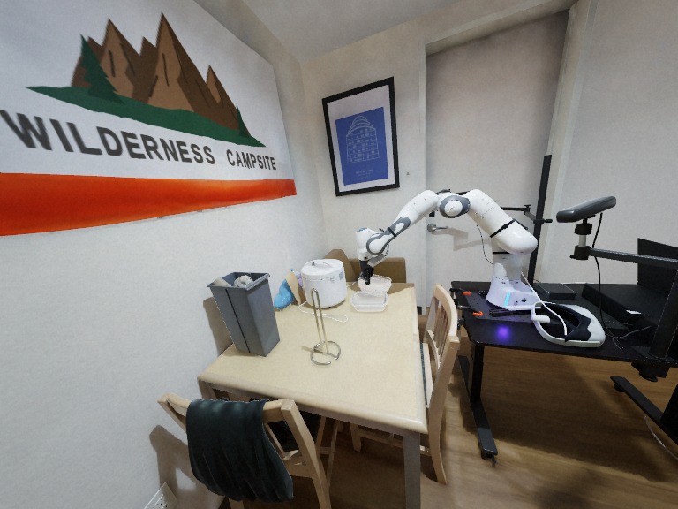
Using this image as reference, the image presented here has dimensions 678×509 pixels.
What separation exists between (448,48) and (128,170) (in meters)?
2.270

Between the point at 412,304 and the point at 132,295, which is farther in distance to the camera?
the point at 412,304

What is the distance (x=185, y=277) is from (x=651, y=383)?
9.158 ft

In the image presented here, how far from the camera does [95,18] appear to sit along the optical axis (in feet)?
2.005

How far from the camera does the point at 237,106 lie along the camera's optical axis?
1.120 m

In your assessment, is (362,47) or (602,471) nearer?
(602,471)

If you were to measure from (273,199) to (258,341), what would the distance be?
0.925 m

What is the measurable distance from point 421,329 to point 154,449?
78.78 inches

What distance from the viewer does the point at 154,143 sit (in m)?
0.746

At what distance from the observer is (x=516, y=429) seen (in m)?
1.163

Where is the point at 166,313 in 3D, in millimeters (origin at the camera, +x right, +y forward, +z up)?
(-658, 767, -224)

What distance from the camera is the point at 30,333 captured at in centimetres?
49.2

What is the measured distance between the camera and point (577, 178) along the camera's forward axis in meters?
1.507

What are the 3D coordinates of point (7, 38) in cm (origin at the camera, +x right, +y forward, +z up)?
(-77.9, 47.3, 50.7)

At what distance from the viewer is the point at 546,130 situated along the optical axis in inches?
62.23

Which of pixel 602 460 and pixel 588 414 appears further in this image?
pixel 588 414

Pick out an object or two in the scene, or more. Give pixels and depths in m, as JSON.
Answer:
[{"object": "white rice cooker", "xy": [329, 293], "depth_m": 1.162}, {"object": "wooden chair", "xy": [443, 335], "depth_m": 0.998}, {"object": "headset", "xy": [575, 316], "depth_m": 0.843}, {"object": "dark cloth", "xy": [216, 456], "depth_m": 0.591}, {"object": "gray trash bin", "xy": [247, 312], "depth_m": 0.830}, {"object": "small computer", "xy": [551, 291], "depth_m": 1.063}]

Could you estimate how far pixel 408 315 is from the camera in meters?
1.048
